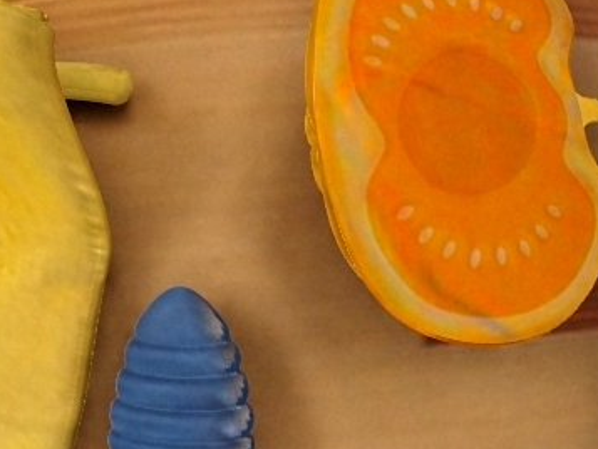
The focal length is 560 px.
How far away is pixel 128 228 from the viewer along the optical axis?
100mm

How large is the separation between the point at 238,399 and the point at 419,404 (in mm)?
38

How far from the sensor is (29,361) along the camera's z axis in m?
0.09

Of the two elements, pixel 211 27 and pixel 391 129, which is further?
pixel 211 27

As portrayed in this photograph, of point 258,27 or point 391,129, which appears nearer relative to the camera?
point 391,129

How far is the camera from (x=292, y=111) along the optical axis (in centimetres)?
10.3

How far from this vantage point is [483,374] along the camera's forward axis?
0.346ft

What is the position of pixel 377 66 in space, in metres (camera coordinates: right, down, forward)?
(0.011, -0.020, 0.070)

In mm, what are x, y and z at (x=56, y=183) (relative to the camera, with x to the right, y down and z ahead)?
(-39, -7, 84)

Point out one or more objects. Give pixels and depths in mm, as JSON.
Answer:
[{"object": "orange toy food", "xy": [459, 39], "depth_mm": 73}, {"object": "fork", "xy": [198, 434], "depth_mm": 83}]

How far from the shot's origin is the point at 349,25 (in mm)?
70

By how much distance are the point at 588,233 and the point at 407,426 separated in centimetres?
5.2

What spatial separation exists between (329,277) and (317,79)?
45 millimetres

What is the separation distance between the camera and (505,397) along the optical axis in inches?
4.17

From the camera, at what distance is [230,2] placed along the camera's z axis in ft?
0.33

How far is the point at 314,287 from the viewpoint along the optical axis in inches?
4.05
